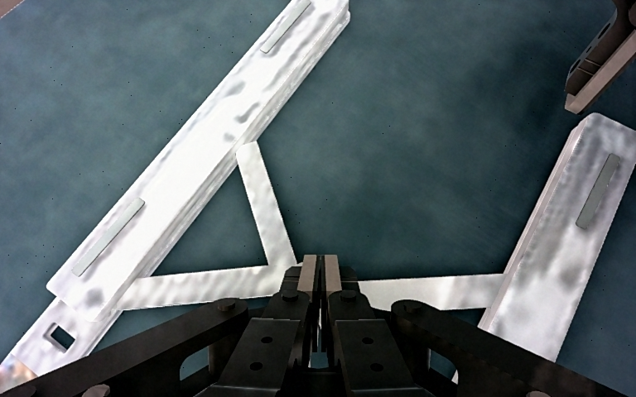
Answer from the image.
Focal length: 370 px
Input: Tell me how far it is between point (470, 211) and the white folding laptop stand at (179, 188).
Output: It comes to 0.146 m.
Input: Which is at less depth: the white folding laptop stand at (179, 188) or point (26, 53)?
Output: The closer one is the white folding laptop stand at (179, 188).
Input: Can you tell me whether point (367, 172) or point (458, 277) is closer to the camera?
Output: Point (458, 277) sits closer.
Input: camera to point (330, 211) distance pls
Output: Maybe 0.188 m.
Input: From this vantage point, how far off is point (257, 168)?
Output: The depth is 0.188 m.
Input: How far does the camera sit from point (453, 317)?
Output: I'd say 0.100 m.
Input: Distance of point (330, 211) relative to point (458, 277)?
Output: Around 0.068 m, point to point.
